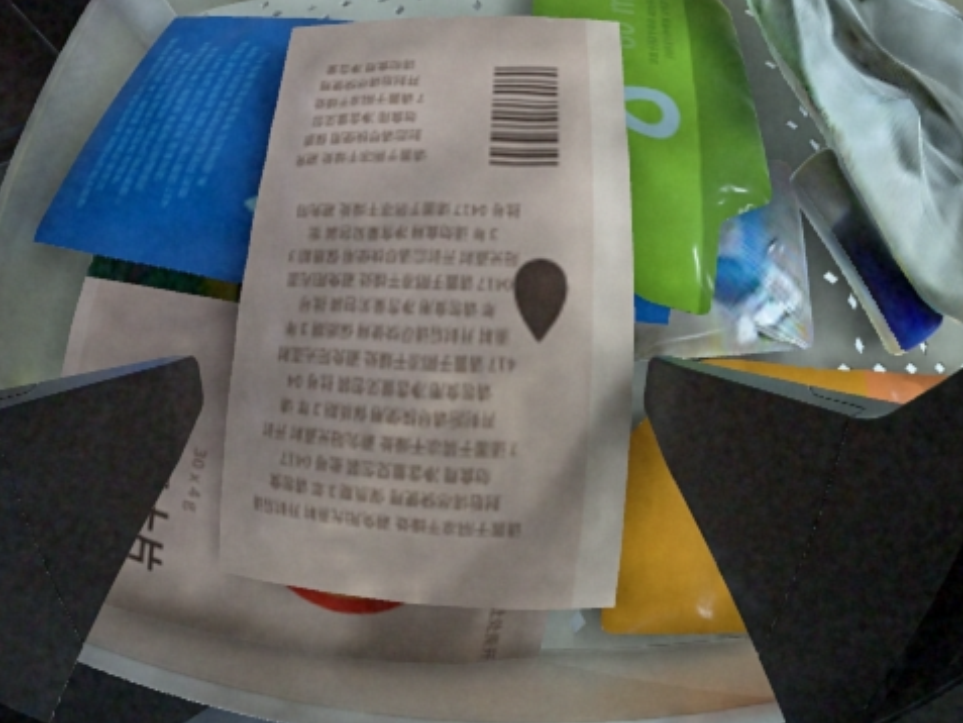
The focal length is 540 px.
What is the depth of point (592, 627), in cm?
11.0
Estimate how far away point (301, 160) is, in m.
0.115
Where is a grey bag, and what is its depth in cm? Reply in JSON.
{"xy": [955, 118], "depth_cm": 9.6}
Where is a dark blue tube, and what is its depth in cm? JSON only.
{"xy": [881, 285], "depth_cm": 10.6}
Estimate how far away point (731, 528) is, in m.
0.067
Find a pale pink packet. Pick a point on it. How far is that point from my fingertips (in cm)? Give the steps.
Where the fingertips would meet: at (420, 387), depth: about 9.9 cm
Pale pink packet: at (459, 334), depth: about 10.1 cm
Forward = object depth - fingertip depth = 10.1 - 9.9 = 0.2 cm
Right of the fingertips: about 0.7 cm
Down from the fingertips: about -1.0 cm
Total distance = sqrt(forward^2 + right^2 + down^2) = sqrt(0.2^2 + 0.7^2 + (-1.0)^2) = 1.2 cm
